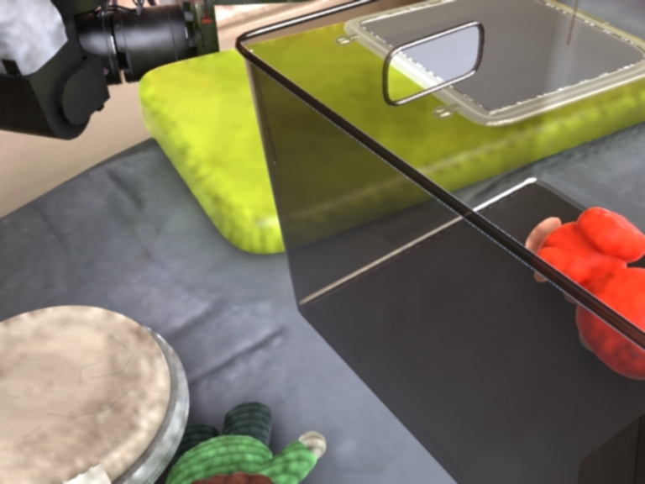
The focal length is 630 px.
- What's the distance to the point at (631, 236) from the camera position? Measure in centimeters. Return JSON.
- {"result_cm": 27.9}
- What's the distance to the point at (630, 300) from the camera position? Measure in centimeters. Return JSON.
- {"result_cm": 25.1}
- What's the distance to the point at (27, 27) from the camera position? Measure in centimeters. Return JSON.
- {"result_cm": 39.5}
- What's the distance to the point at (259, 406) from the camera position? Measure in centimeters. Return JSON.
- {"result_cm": 24.5}
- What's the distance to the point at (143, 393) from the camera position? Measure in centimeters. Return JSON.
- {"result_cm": 23.0}
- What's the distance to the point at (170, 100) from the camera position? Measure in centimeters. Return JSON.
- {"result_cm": 41.4}
